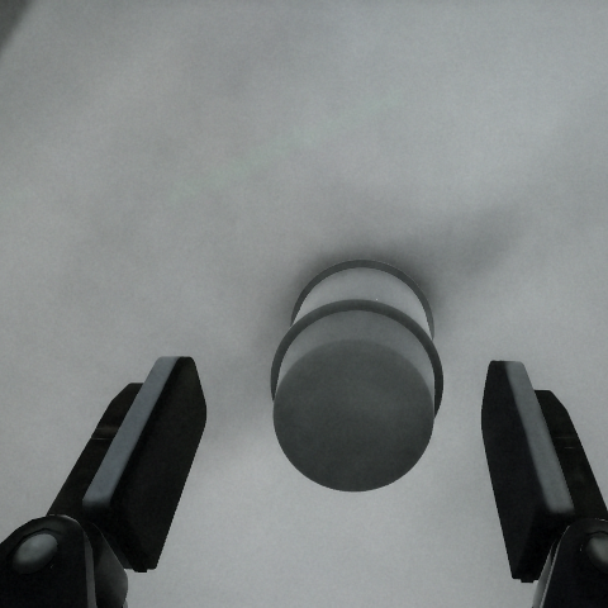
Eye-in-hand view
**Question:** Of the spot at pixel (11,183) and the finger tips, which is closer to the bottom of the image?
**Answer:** The finger tips.

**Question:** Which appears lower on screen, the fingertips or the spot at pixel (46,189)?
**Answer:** The fingertips.

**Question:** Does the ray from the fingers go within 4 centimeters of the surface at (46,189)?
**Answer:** No.

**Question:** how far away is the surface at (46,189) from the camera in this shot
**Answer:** 14.8 centimeters.

